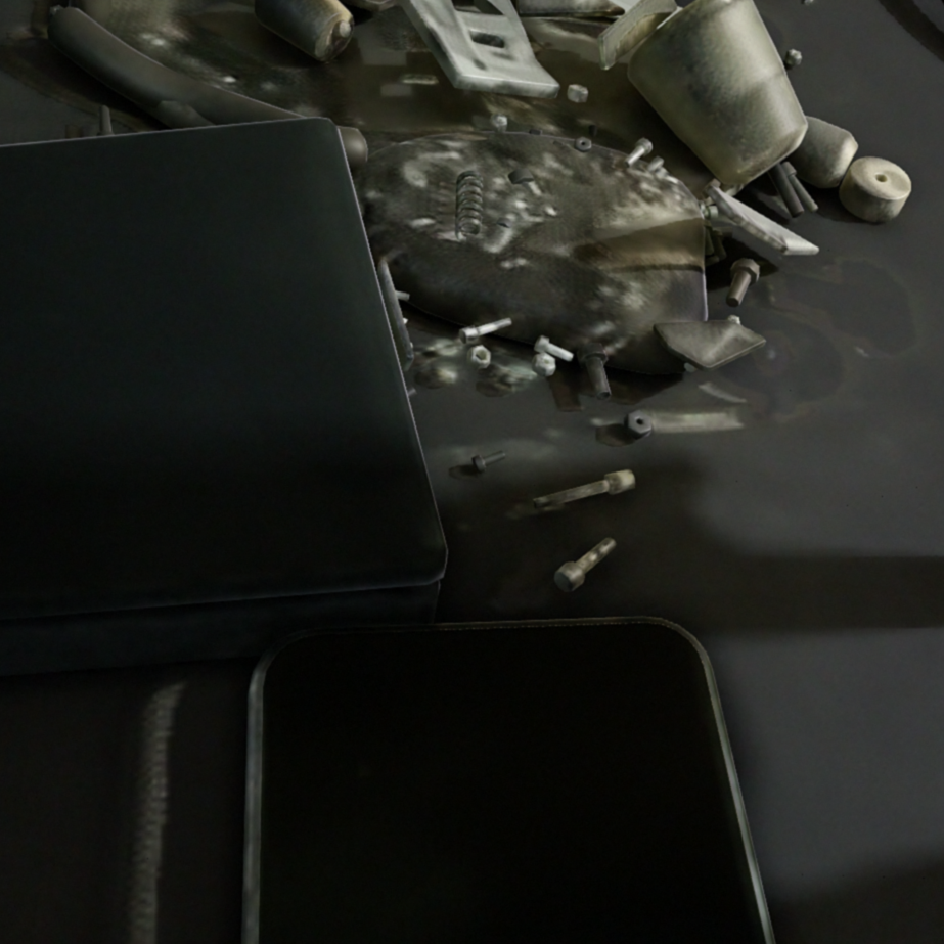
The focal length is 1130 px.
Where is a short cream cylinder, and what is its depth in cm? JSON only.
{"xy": [873, 183], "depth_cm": 29.8}
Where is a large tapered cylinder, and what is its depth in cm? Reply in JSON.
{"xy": [717, 77], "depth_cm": 26.8}
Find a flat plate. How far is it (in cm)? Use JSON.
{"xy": [505, 46], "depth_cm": 27.4}
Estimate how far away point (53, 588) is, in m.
0.177
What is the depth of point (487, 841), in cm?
17.2
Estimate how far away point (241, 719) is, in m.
0.196
